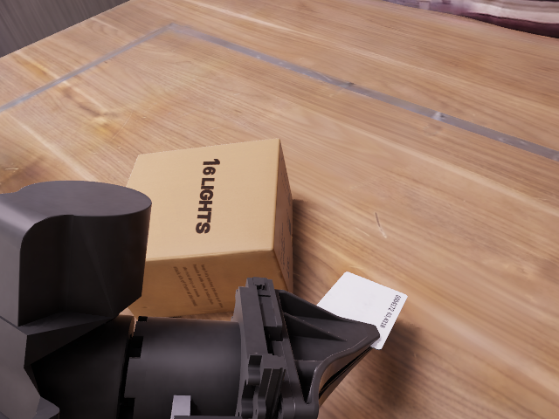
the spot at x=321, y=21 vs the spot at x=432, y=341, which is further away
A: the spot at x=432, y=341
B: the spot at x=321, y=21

B

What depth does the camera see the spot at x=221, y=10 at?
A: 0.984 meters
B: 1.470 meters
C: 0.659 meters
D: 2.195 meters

A

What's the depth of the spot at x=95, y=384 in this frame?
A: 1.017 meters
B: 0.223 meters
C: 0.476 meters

B

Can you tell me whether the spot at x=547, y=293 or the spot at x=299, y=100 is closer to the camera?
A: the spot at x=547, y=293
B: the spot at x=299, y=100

A

